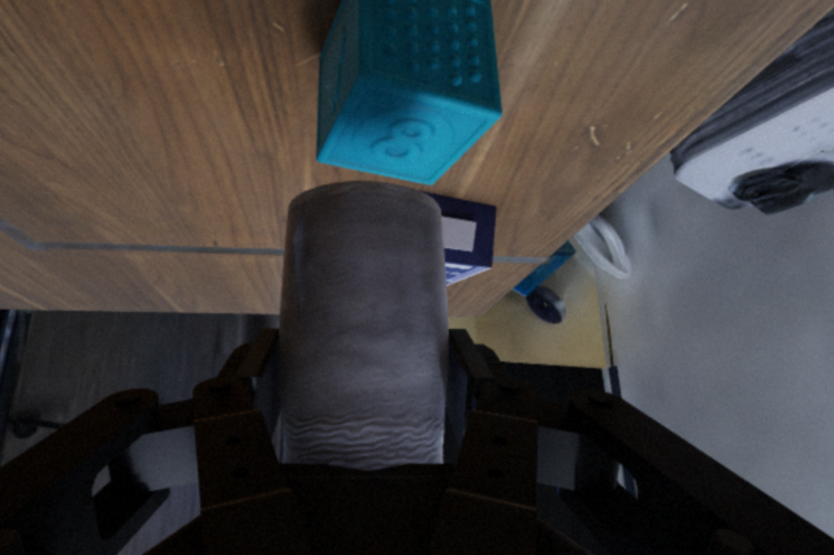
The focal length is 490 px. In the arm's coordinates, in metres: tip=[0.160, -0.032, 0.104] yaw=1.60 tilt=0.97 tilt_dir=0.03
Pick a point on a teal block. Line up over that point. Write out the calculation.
Teal block: at (376, 103)
Where the gripper would land: (363, 123)
Offset right in the picture: about 0.004 m
Offset up in the picture: about 0.010 m
Picture right, in the arm's axes = (cos(yaw), sin(yaw)) = (cos(1.60), sin(1.60)) = (-0.029, 1.000)
Picture up, in the arm's axes = (-sin(yaw), cos(yaw)) = (-1.000, -0.029)
Move = offset right * picture right + offset up * picture up = 0.004 * (-0.029, 1.000) + 0.010 * (-1.000, -0.029) = (-0.010, 0.004) m
Goal = tip + move = (0.160, -0.032) + (-0.010, 0.004) = (0.150, -0.028) m
Distance to move = sqrt((-0.010)^2 + 0.004^2) = 0.011 m
Already lined up (within 0.02 m)? 0.011 < 0.02, so yes
